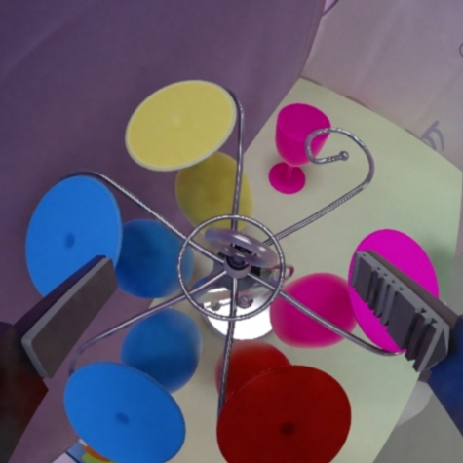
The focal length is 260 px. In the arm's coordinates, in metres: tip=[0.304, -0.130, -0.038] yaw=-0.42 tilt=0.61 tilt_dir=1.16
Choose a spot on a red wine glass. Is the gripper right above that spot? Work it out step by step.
Red wine glass: pixel (262, 412)
Going straight down, the gripper lands at: (236, 288)
Offset right in the image ≈ 0.011 m
Offset up in the image ≈ -0.066 m
Image right, in the arm's axes = (cos(yaw), sin(yaw)) = (cos(-0.42), sin(-0.42)) = (0.913, -0.408)
Image up, in the arm's axes = (-sin(yaw), cos(yaw)) = (0.408, 0.913)
Move = offset right × image right + offset up × image up = 0.011 × (0.913, -0.408) + (-0.066) × (0.408, 0.913) = (-0.017, -0.065) m
New position = tip + move = (0.304, -0.130) + (-0.017, -0.065) = (0.287, -0.195) m
Length of the move = √((-0.017)² + (-0.065)²) = 0.067 m
Lined up (within 0.02 m)? 0.067 ≥ 0.02, so no
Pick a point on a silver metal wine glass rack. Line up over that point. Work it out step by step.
Silver metal wine glass rack: pixel (224, 291)
Going straight down, the gripper lands at: (236, 288)
Offset right in the image ≈ -0.014 m
Offset up in the image ≈ 0.010 m
Image right, in the arm's axes = (cos(yaw), sin(yaw)) = (cos(-0.42), sin(-0.42)) = (0.913, -0.408)
Image up, in the arm's axes = (-sin(yaw), cos(yaw)) = (0.408, 0.913)
Move = offset right × image right + offset up × image up = -0.014 × (0.913, -0.408) + 0.010 × (0.408, 0.913) = (-0.009, 0.015) m
New position = tip + move = (0.304, -0.130) + (-0.009, 0.015) = (0.295, -0.115) m
Length of the move = √((-0.009)² + 0.015²) = 0.017 m
Lined up before moving (within 0.02 m)? 0.017 < 0.02, so yes
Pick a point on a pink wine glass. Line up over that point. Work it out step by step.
Pink wine glass: pixel (297, 129)
Going straight down, the gripper lands at: (236, 288)
Offset right in the image ≈ 0.103 m
Offset up in the image ≈ 0.284 m
Image right, in the arm's axes = (cos(yaw), sin(yaw)) = (cos(-0.42), sin(-0.42)) = (0.913, -0.408)
Image up, in the arm's axes = (-sin(yaw), cos(yaw)) = (0.408, 0.913)
Move = offset right × image right + offset up × image up = 0.103 × (0.913, -0.408) + 0.284 × (0.408, 0.913) = (0.210, 0.217) m
New position = tip + move = (0.304, -0.130) + (0.210, 0.217) = (0.514, 0.087) m
Length of the move = √(0.210² + 0.217²) = 0.302 m
Lined up before moving (within 0.02 m)? 0.302 ≥ 0.02, so no
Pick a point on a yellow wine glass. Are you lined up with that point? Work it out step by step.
Yellow wine glass: pixel (191, 138)
Going straight down, the gripper lands at: (236, 288)
Offset right in the image ≈ -0.026 m
Offset up in the image ≈ 0.088 m
Image right, in the arm's axes = (cos(yaw), sin(yaw)) = (cos(-0.42), sin(-0.42)) = (0.913, -0.408)
Image up, in the arm's axes = (-sin(yaw), cos(yaw)) = (0.408, 0.913)
Move = offset right × image right + offset up × image up = -0.026 × (0.913, -0.408) + 0.088 × (0.408, 0.913) = (0.012, 0.091) m
New position = tip + move = (0.304, -0.130) + (0.012, 0.091) = (0.316, -0.039) m
Length of the move = √(0.012² + 0.091²) = 0.092 m
Lined up (within 0.02 m)? 0.092 ≥ 0.02, so no
